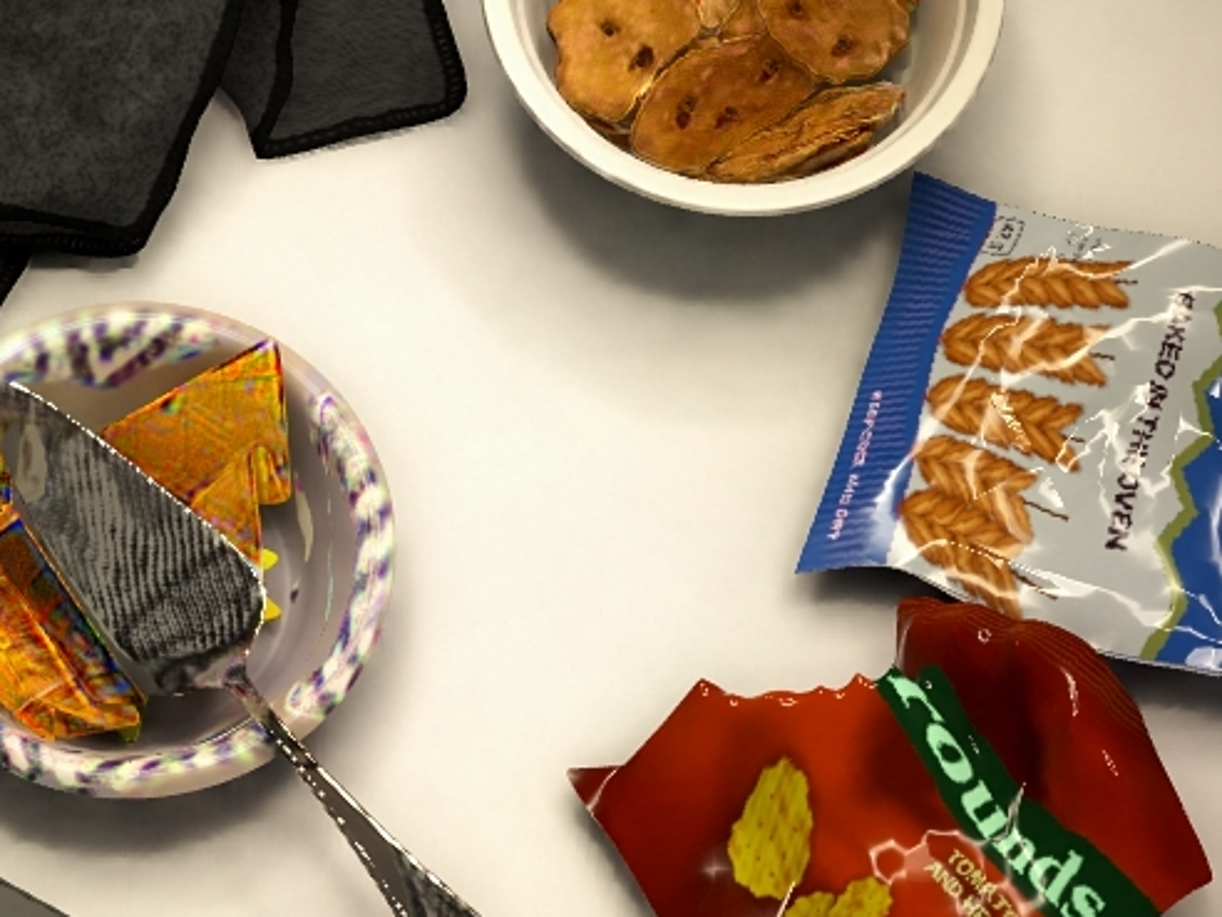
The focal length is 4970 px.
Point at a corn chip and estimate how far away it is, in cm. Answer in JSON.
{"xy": [190, 448], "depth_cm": 145.4}
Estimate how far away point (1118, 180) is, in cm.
151.3
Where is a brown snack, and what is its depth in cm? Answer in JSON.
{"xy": [736, 88], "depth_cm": 149.4}
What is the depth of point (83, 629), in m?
1.430
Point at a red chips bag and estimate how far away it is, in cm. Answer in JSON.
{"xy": [833, 893], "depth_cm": 140.7}
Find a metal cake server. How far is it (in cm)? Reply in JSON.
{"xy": [93, 525], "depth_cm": 143.6}
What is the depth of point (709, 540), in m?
1.472
